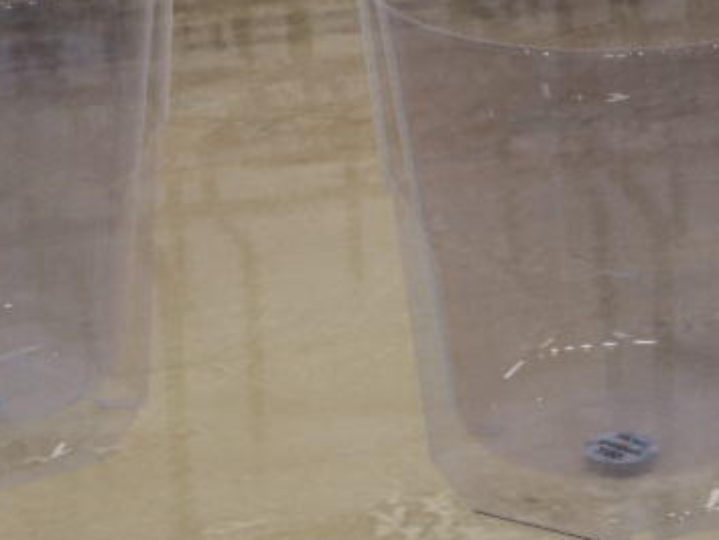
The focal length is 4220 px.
(1) What's the depth of the spot at 303,266 in this frame? (Unit: mm)
Solution: 799 mm
(2) The spot at 334,195 is how far from the camera? (Unit: mm)
Solution: 832 mm
(3) How far off is the spot at 275,33 from whoever took this picture? (Unit: mm)
Solution: 922 mm
(4) how far away is the spot at 370,112 from the spot at 252,524
(Unit: mm)
Solution: 193 mm
